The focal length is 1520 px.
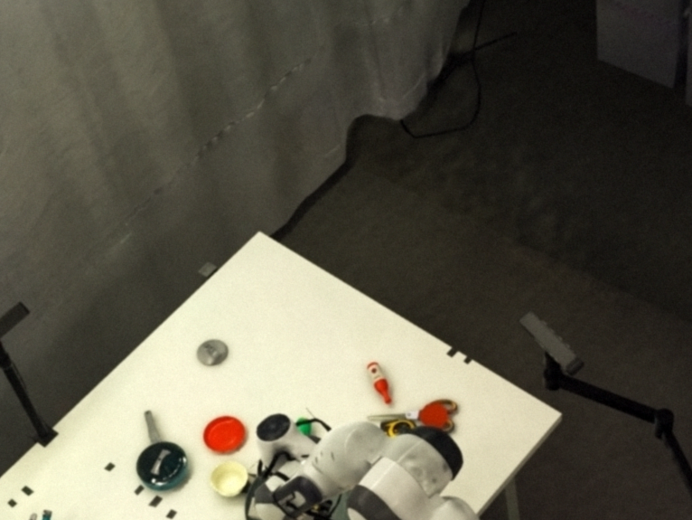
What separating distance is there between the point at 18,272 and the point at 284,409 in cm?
81.7

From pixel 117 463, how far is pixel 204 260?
46.92 inches

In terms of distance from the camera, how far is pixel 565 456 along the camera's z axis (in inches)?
164.07

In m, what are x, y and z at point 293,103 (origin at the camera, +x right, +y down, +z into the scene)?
(-0.155, -0.459, 4.463)

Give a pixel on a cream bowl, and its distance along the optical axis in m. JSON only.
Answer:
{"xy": [225, 474], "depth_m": 3.337}

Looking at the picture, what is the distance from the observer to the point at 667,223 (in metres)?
4.639

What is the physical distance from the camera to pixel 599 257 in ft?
15.044

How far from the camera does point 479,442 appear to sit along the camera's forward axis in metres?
3.332

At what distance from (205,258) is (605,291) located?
1.191 metres

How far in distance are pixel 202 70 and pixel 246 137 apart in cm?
32.2

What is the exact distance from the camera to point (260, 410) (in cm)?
344.6

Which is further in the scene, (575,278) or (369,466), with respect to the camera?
(575,278)

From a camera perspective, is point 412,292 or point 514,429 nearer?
point 514,429

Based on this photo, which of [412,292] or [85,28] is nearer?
[85,28]

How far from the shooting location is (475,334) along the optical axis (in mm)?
4455

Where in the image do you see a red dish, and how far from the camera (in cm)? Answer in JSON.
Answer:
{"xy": [221, 431], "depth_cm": 341.3}

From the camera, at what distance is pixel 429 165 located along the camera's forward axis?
4891 mm

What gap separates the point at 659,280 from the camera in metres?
4.507

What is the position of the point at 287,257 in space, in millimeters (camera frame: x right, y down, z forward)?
(-143, -7, 3719)
